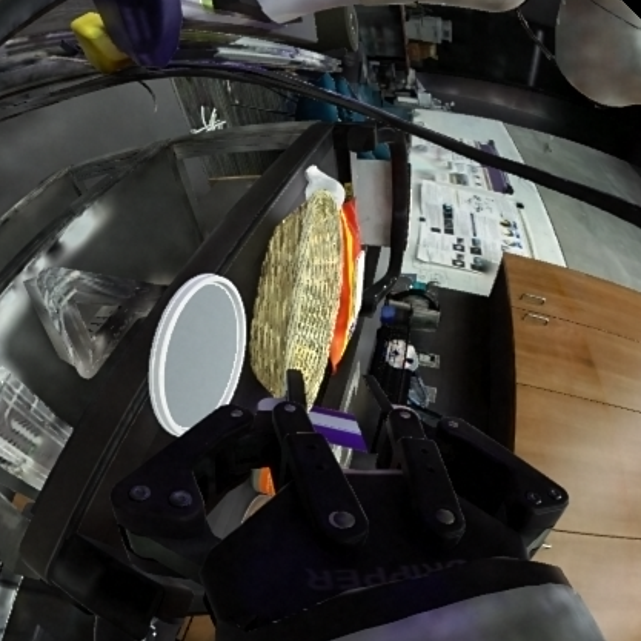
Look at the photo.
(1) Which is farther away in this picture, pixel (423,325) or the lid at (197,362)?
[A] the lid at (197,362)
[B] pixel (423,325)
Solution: B
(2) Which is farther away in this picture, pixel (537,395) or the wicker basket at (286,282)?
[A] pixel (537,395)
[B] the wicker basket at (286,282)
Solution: A
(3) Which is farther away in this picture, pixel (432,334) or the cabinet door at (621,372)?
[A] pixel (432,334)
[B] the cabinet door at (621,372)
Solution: A
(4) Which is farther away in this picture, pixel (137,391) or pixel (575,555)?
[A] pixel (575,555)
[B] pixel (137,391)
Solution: A
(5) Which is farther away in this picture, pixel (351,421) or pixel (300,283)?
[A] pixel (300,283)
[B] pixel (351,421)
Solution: B
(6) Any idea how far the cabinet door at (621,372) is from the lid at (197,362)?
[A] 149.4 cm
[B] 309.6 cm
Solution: A
